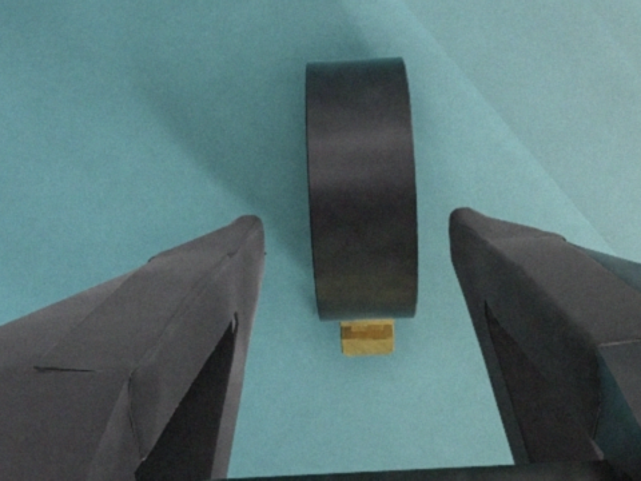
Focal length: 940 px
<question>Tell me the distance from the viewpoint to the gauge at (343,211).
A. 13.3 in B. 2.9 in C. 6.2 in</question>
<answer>C. 6.2 in</answer>
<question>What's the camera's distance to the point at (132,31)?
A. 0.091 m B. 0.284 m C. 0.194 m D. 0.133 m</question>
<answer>C. 0.194 m</answer>
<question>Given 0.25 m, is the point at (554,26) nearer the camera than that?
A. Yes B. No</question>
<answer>A. Yes</answer>
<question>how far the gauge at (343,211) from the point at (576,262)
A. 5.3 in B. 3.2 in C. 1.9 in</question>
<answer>C. 1.9 in</answer>
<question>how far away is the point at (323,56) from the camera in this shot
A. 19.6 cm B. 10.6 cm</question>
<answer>A. 19.6 cm</answer>
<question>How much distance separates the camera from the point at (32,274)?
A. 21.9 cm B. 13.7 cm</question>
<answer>A. 21.9 cm</answer>
